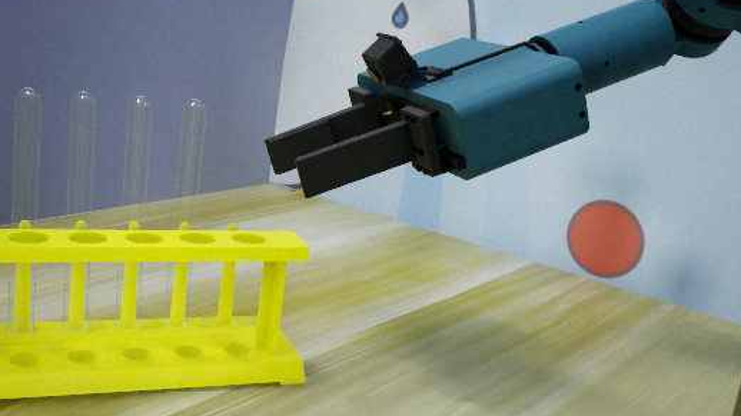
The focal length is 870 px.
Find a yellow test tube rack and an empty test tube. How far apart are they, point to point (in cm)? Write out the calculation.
Yellow test tube rack: pixel (189, 363), depth ≈ 52.3 cm
Empty test tube: pixel (136, 145), depth ≈ 52.7 cm
Gap in the image plane ≈ 13.5 cm
Depth gap = 52.7 − 52.3 = 0.4 cm
Straight-line distance = √(gap in the image plane² + depth gap²) = √(13.5² + 0.4²) = 13.5 cm
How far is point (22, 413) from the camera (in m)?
0.474
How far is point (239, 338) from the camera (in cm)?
56.9
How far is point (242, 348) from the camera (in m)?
0.559
